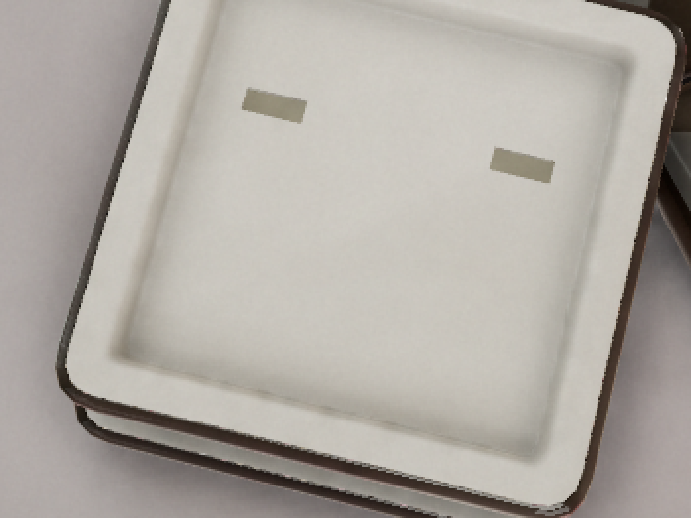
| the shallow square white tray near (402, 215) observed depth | 16.8 cm |
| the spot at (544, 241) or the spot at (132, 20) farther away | the spot at (132, 20) |
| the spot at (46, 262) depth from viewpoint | 19.1 cm |
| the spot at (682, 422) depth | 18.6 cm |
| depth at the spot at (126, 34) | 19.7 cm |
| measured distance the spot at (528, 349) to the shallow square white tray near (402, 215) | 1.8 cm |
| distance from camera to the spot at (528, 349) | 16.5 cm |
